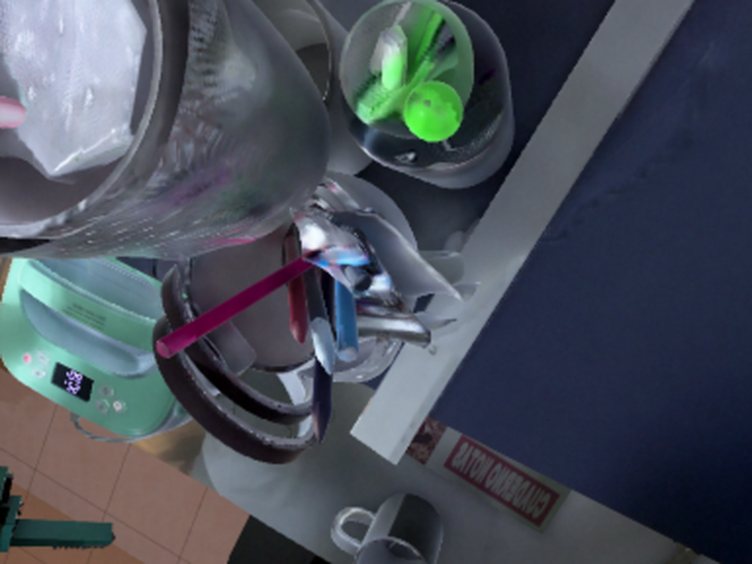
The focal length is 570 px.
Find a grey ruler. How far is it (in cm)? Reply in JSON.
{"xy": [596, 79], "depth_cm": 29.1}
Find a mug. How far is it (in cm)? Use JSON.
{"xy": [418, 525], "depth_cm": 63.3}
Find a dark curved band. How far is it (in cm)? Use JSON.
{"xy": [257, 408], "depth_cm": 23.4}
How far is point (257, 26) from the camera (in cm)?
15.0
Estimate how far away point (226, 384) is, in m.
0.227
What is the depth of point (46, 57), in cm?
14.5
